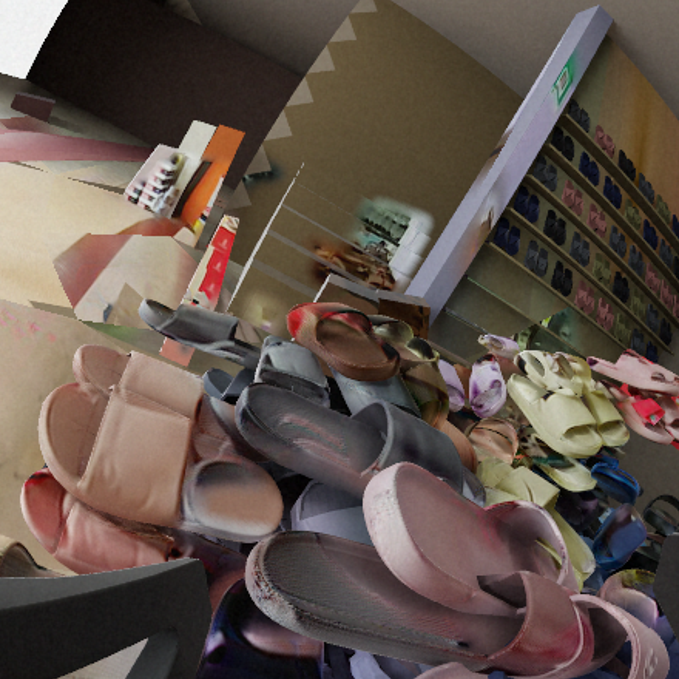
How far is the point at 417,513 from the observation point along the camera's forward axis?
0.254 metres

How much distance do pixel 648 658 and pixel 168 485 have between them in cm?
34.6

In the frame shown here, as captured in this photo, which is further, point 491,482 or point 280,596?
point 491,482

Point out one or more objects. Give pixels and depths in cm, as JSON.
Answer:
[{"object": "blue slipper", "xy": [614, 528], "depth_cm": 52.6}, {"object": "brown sandals", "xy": [326, 332], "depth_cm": 63.8}]

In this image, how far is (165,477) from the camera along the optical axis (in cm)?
29.1

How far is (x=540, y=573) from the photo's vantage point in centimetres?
32.1

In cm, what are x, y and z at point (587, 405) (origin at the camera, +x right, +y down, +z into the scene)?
(47.3, 13.5, 71.4)

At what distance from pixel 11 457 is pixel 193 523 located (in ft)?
4.145

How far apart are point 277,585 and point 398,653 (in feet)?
0.261

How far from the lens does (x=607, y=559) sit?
1.531ft

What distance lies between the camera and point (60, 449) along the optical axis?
0.268m

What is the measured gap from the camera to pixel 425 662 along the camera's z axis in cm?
19.3

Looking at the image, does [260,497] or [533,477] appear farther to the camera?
[533,477]

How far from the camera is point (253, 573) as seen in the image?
8.46 inches

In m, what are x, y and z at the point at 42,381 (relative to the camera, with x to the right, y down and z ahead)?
(-1.226, 0.197, 1.452)

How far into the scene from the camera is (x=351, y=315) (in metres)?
0.689

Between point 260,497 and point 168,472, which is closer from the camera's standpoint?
point 168,472

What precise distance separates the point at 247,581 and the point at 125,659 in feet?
0.366
